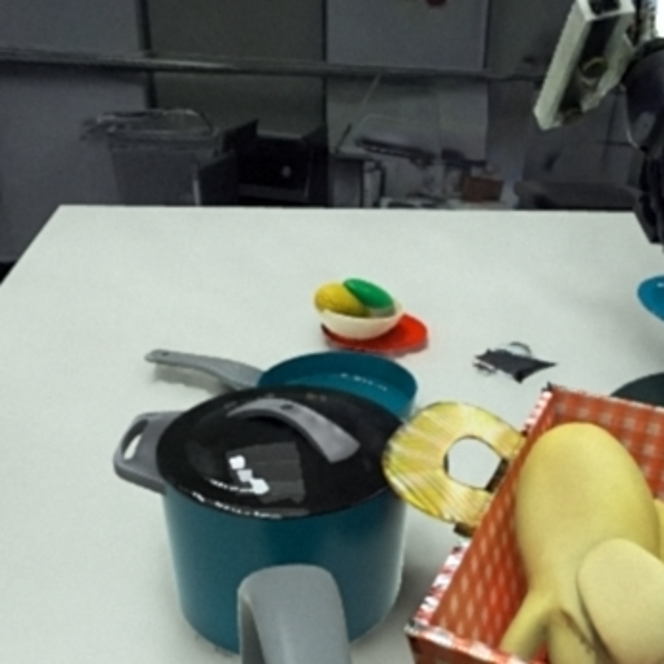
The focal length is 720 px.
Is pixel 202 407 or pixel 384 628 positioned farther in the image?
pixel 202 407

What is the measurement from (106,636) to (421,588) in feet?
0.48

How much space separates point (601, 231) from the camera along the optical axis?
3.445 feet

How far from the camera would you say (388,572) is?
1.045 ft

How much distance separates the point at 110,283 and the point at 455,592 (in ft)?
2.02

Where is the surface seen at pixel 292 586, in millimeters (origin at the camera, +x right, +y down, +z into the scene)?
(-9, 65, 183)

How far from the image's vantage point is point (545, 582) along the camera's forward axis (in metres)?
0.24

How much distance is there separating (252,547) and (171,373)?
0.31m

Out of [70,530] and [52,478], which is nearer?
[70,530]

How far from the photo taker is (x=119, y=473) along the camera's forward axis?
1.018ft

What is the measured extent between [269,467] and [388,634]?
103 mm

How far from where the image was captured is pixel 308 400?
1.154 feet

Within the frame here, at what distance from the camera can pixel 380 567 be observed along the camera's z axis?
31.0 cm

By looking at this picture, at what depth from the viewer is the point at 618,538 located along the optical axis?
9.25 inches

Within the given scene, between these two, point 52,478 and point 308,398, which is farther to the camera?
point 52,478

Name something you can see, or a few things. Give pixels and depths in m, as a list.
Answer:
- yellow plush toy [599,544]: 0.229 m

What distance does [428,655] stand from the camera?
202 millimetres

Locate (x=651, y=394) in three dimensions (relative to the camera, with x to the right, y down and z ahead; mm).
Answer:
(235, 46, 498)
